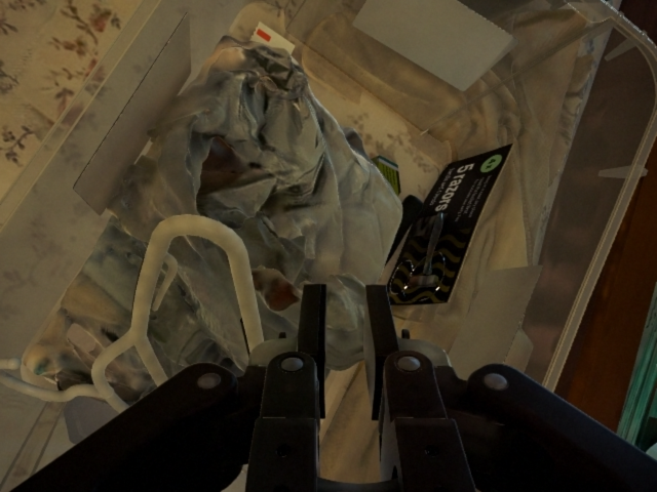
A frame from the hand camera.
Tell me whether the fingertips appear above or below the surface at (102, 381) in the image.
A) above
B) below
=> A
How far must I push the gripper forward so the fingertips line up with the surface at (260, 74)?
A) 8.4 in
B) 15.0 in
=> B
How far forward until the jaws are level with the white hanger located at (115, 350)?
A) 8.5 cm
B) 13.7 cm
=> B
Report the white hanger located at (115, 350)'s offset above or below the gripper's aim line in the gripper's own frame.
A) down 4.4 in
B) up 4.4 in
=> A
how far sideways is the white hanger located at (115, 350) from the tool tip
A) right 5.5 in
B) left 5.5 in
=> B
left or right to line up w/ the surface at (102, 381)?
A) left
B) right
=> A
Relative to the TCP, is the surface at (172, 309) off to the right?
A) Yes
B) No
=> B
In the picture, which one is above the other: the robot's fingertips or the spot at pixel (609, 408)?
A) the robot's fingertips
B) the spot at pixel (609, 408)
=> A
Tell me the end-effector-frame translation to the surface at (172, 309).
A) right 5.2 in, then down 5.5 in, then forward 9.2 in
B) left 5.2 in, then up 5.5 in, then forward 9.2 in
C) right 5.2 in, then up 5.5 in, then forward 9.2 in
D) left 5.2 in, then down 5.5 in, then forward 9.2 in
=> D
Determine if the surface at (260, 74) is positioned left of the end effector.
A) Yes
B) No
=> A
